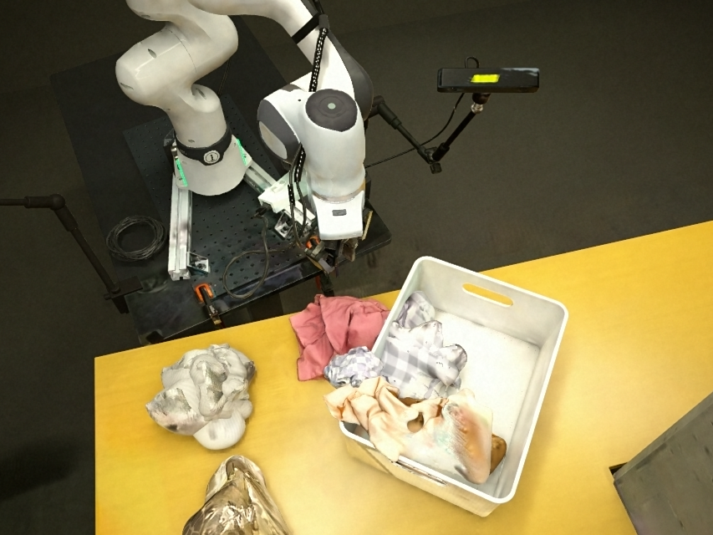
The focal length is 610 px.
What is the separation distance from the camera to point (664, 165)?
8.232 feet

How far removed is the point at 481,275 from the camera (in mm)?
1148

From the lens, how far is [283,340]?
125.8 centimetres

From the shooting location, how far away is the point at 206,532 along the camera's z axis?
36.52 inches

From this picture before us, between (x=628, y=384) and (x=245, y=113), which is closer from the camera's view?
(x=628, y=384)

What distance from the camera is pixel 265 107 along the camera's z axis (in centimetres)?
85.0

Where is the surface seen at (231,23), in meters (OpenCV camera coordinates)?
(-0.244, -0.476, 1.182)

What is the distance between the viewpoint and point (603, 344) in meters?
1.244

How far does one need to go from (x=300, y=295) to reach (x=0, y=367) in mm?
1054

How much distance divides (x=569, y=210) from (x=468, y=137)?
535 millimetres

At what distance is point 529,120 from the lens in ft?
8.750

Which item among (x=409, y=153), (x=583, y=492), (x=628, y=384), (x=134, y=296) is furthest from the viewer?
(x=409, y=153)

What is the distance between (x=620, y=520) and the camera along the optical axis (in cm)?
106.0

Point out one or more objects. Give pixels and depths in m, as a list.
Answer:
- light grey cloth (213, 415): 1.073 m
- checkered lavender cloth (418, 343): 1.115 m

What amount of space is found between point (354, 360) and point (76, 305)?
152.9 cm

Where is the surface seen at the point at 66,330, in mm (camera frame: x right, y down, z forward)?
(-1027, 223, 2126)

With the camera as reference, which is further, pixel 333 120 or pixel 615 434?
pixel 615 434

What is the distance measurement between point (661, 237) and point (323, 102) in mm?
955
